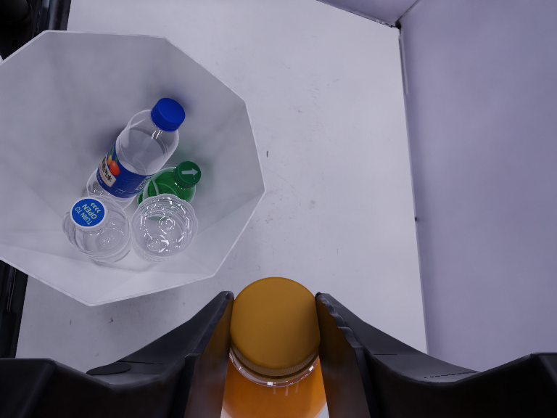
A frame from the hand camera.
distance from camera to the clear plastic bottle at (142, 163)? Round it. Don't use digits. thirty-seven centimetres
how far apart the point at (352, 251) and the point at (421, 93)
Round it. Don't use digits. forty-three centimetres
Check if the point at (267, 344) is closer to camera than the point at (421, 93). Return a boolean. true
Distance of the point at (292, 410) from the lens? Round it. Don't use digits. fourteen centimetres
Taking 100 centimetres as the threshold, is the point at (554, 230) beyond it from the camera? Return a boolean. false
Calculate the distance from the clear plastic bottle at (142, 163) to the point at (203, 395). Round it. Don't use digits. thirty-three centimetres
